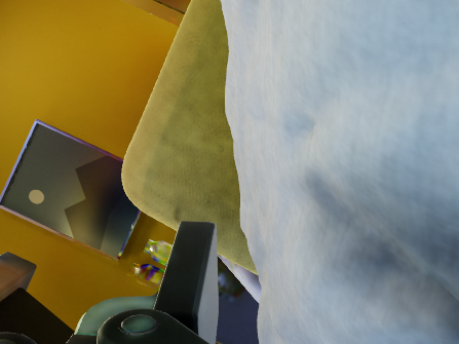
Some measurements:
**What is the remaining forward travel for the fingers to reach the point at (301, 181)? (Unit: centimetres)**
1.2cm

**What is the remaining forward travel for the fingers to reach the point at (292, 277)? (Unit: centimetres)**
1.7cm

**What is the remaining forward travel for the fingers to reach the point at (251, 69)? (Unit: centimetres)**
4.6cm

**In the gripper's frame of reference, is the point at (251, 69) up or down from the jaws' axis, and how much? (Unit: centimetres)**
up by 2.5cm

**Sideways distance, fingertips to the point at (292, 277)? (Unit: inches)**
left by 1.1in

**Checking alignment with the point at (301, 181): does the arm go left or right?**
left

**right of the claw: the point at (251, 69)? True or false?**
false

